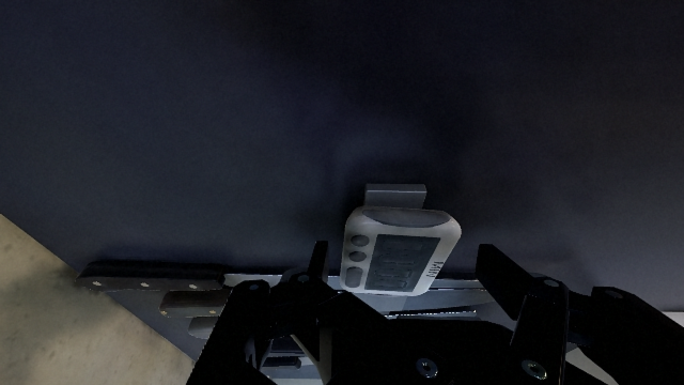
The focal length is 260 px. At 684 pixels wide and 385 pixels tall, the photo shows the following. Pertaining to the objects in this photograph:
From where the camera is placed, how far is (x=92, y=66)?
0.360 ft

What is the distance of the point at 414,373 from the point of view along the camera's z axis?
62mm

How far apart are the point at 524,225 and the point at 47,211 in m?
0.31

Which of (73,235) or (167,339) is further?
(167,339)

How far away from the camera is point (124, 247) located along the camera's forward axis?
198 millimetres

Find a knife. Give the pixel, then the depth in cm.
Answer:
(118, 270), 20.1 cm

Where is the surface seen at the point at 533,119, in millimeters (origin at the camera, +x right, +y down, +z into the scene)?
(91, -35, 124)

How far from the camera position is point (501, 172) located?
0.15 m

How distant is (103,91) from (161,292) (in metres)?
0.20

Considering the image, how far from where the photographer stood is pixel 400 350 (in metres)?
0.07

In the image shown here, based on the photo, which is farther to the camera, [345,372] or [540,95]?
[540,95]

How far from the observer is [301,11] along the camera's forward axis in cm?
9.6

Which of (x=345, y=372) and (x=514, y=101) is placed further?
(x=514, y=101)

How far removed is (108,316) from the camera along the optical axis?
25.5 cm

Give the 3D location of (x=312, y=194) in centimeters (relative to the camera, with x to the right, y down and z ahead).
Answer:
(-1.8, 0.1, 15.8)

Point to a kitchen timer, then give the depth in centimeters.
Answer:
[369, 259], 15.5 centimeters

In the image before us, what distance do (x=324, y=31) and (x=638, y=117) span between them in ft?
0.49

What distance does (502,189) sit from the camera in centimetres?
15.4

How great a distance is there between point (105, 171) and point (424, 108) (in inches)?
6.92
